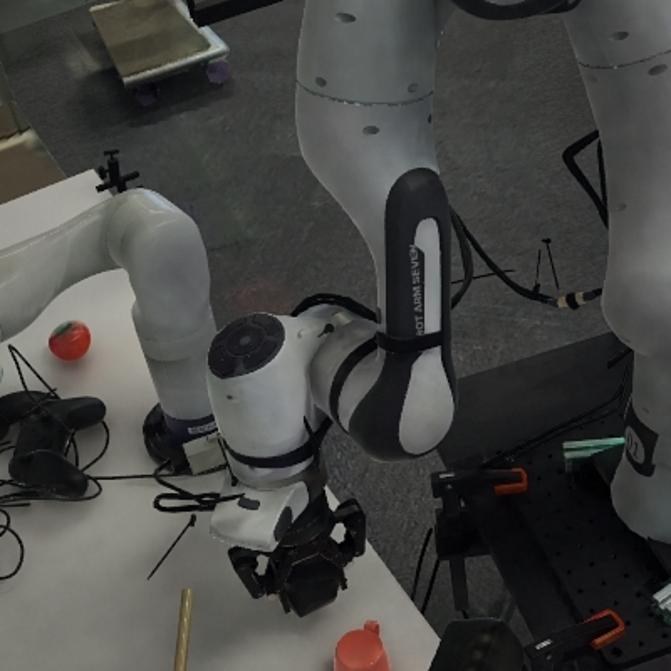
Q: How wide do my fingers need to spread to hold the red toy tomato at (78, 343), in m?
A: approx. 0.06 metres
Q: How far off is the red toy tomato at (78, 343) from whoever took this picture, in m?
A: approx. 1.55 metres
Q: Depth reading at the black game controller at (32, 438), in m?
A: approx. 1.41 metres
